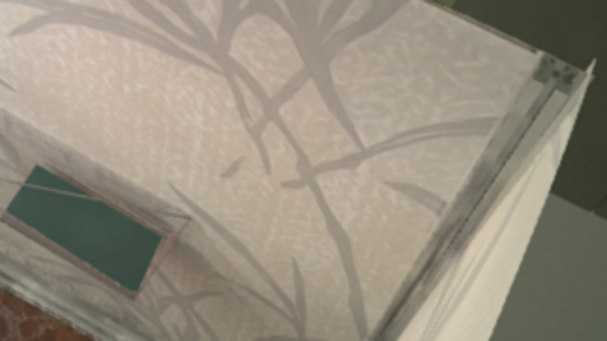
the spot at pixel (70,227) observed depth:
125 centimetres
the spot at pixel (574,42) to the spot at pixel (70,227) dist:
146 centimetres
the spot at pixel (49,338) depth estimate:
150 centimetres
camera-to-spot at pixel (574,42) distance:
227 centimetres
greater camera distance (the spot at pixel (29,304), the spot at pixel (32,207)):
the spot at pixel (29,304)
